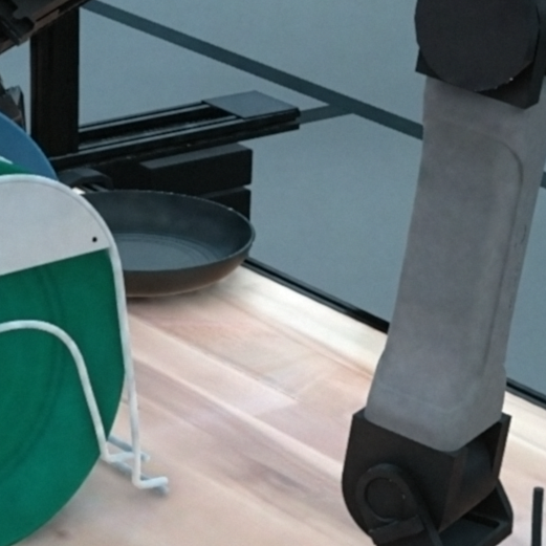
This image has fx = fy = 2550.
Prompt: how far the spot at pixel (422,212) from the spot at pixel (41,355)
[meters]
Response: 0.41 m.

Prompt: Which sits further from the lens, the spot at pixel (155,332) or the spot at pixel (422,212)?
Response: The spot at pixel (155,332).

Prompt: Report the depth value at the spot at pixel (79,441). [meters]
Response: 1.63 m.

Prompt: Camera-to-spot at pixel (415,226) range in meters?
Response: 1.30 m.

Prompt: Distance of the spot at pixel (435,454) from the lens in meters?
Response: 1.32 m.

Prompt: Which is nearer to us in this shot, the spot at pixel (41,355) or the spot at pixel (100,174)?
Response: The spot at pixel (41,355).

Prompt: What is the distance between the spot at pixel (435,454) and the spot at pixel (415,226), measured point to point in meters?
Response: 0.12 m.

